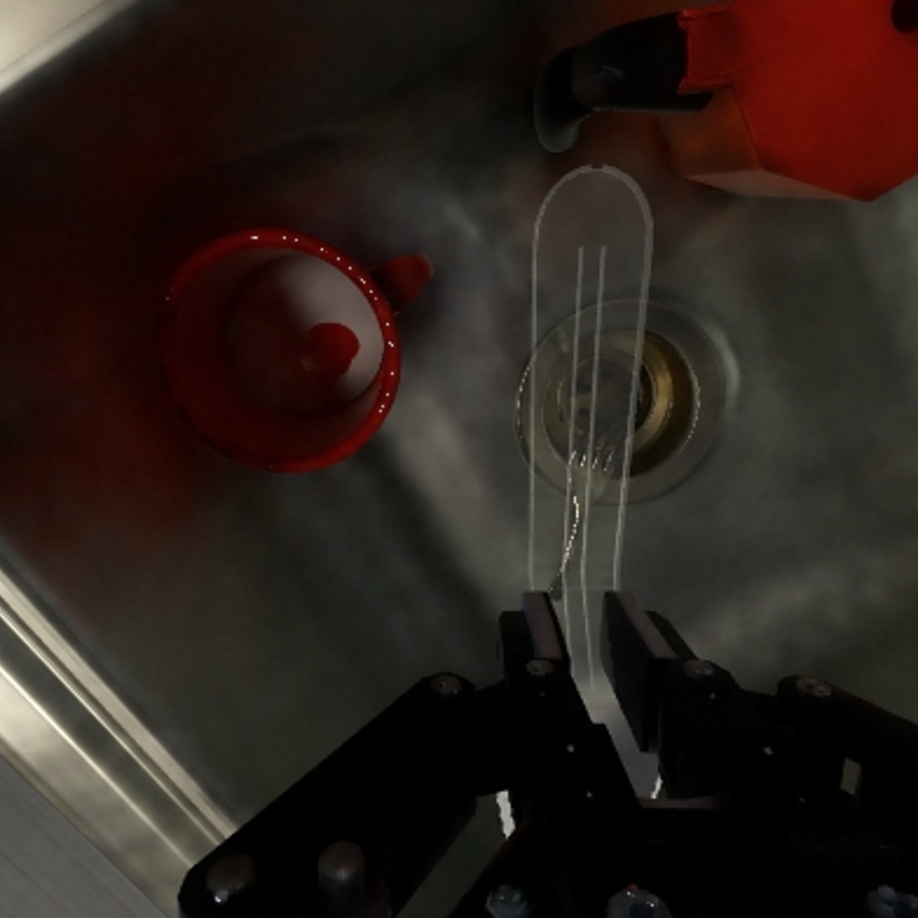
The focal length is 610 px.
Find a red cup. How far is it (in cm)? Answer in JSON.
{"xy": [291, 448], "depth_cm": 25.7}
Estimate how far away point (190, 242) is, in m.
0.26
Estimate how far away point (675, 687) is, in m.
0.11
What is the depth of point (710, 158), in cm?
24.9
